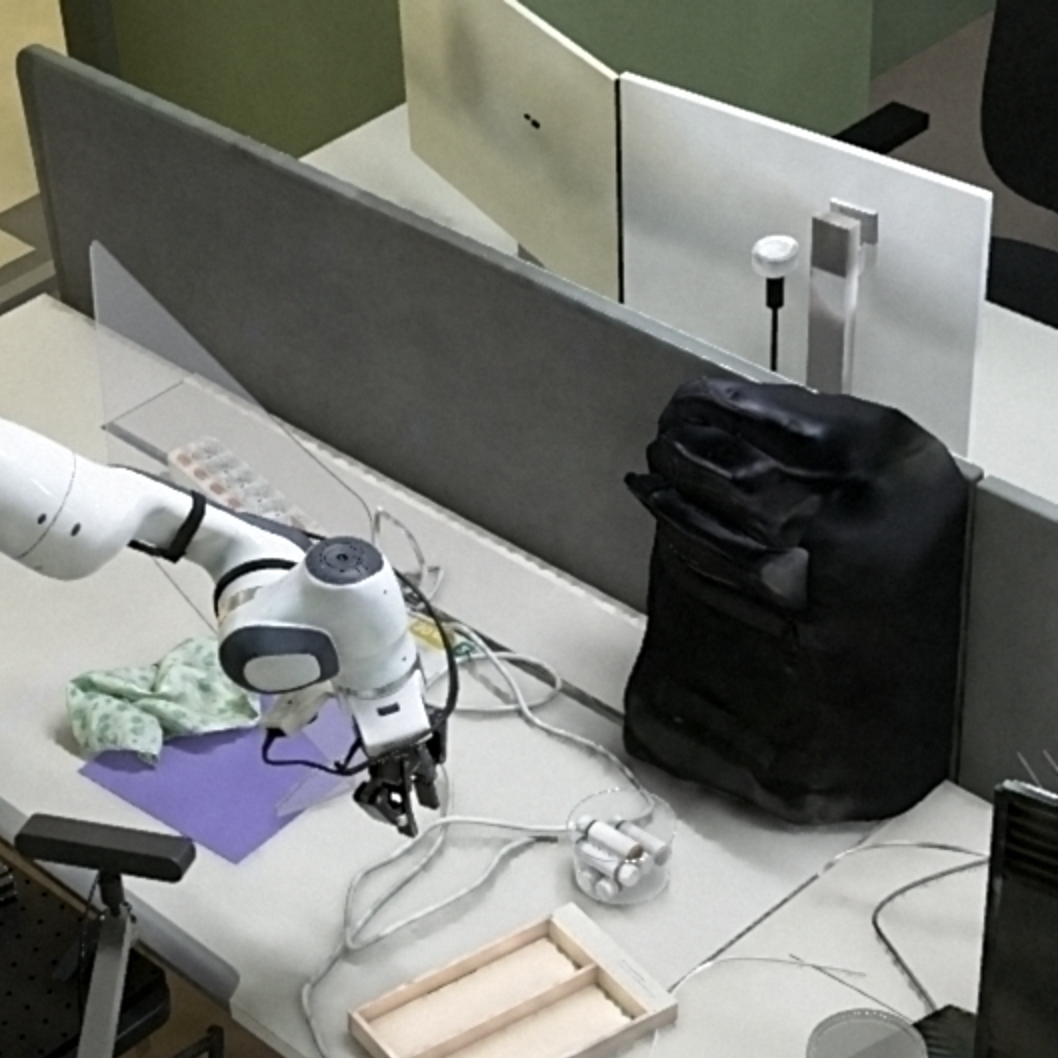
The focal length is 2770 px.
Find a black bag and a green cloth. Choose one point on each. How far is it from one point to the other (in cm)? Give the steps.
Black bag: at (775, 623), depth ~ 286.8 cm
Green cloth: at (187, 677), depth ~ 322.2 cm
Gap in the image plane ~ 62.4 cm
Depth gap = 322.2 - 286.8 = 35.4 cm
Distance = sqrt(gap in the image plane**2 + depth gap**2) = sqrt(62.4**2 + 35.4**2) = 71.7 cm
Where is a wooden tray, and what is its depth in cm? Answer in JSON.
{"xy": [573, 975], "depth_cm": 281.5}
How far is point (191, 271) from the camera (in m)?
3.682
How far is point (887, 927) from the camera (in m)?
2.863
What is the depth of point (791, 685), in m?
2.914
